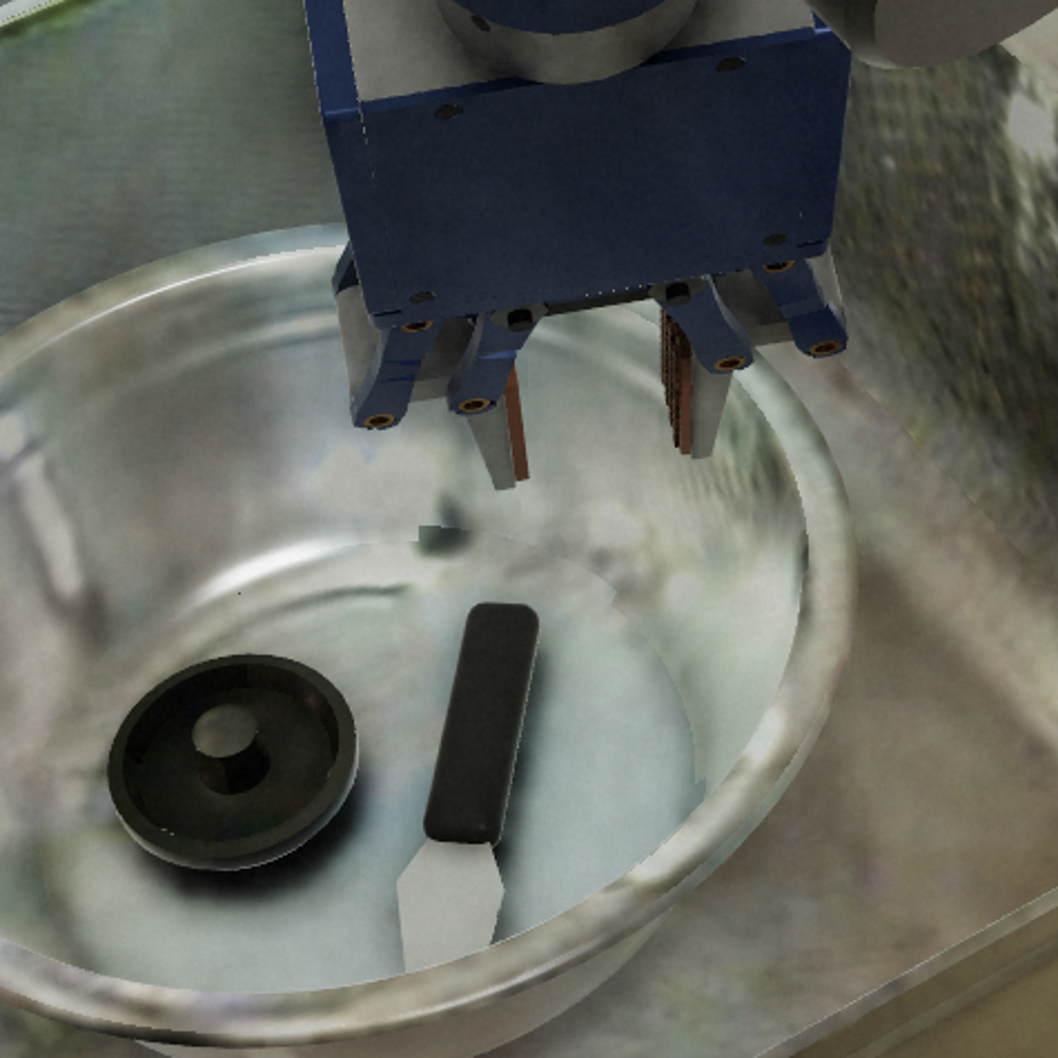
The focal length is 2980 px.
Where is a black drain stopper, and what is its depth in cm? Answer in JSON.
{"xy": [290, 762], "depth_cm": 73.7}
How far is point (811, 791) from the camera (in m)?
0.719
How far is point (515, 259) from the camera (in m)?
0.504
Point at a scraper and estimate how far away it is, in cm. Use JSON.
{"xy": [491, 671], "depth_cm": 74.1}
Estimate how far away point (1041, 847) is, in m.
0.694
